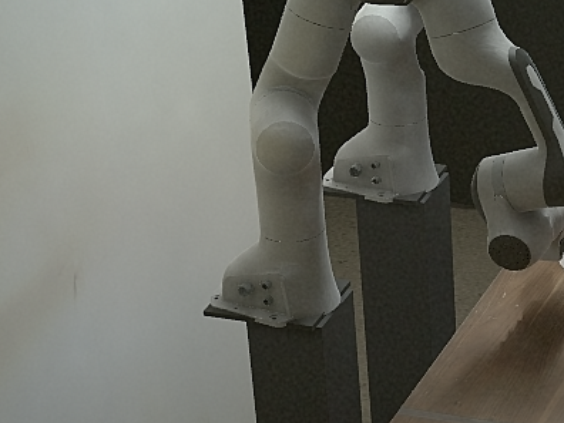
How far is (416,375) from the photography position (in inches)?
149.06

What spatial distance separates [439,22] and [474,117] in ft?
8.20

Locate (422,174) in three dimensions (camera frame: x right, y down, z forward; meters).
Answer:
(0.265, -0.070, 3.632)

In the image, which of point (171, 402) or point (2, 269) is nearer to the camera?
point (2, 269)

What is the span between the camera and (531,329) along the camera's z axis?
3135 mm

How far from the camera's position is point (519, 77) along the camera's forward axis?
2.94 metres

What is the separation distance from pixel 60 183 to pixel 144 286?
0.41m

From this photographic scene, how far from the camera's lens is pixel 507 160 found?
2998mm

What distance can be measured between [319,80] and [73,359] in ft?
2.74

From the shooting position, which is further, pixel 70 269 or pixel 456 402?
pixel 70 269

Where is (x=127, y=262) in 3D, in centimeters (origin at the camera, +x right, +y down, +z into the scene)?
(-30.2, 10.0, 375.8)

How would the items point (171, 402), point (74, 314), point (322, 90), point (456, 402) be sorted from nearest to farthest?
point (456, 402) → point (322, 90) → point (74, 314) → point (171, 402)

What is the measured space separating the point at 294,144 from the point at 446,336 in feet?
3.03

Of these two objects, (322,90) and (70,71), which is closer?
(322,90)

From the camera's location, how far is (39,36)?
11.116 ft

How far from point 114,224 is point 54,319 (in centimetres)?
25.4

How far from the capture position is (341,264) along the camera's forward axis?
5.32 meters

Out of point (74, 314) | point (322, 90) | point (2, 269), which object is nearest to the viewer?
point (322, 90)

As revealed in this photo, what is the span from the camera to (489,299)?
324.0 cm

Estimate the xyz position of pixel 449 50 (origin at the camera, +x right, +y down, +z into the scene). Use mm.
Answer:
(257, -247, 2951)

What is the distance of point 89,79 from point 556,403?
1.14 metres

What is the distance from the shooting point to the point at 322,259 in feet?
10.56

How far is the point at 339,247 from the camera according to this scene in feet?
17.77
